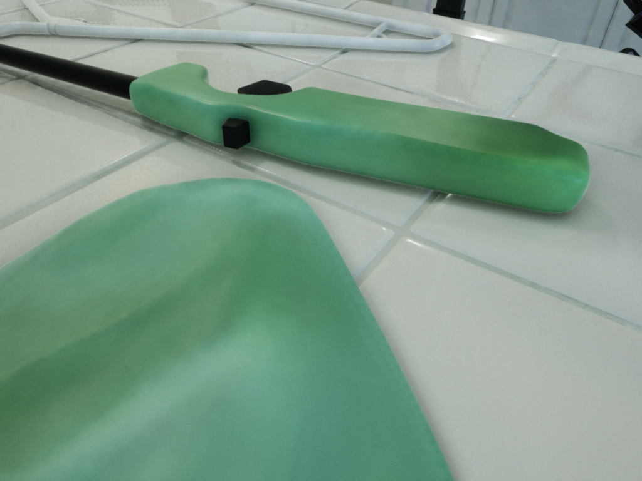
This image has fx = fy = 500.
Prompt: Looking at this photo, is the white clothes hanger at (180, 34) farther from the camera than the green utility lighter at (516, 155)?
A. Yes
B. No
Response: A.

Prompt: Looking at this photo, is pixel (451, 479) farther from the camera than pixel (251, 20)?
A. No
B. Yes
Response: A.

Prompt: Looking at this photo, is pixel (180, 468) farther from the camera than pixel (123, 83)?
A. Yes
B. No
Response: B.

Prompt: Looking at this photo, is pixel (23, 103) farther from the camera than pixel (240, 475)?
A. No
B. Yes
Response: B.

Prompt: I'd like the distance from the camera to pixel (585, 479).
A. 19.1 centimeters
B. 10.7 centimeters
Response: B.

